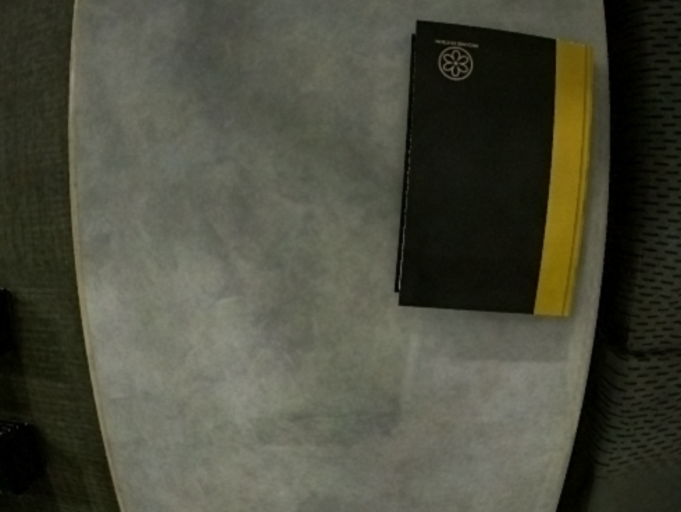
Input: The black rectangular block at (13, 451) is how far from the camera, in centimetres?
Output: 91.9 centimetres
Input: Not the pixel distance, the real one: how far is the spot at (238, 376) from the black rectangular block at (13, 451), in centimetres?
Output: 88.9 centimetres
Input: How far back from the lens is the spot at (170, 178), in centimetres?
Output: 44.9 centimetres
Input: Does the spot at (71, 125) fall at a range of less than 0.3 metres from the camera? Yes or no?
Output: no
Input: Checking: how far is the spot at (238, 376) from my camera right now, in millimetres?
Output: 479 millimetres
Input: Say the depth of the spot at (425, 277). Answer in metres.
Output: 0.401 metres
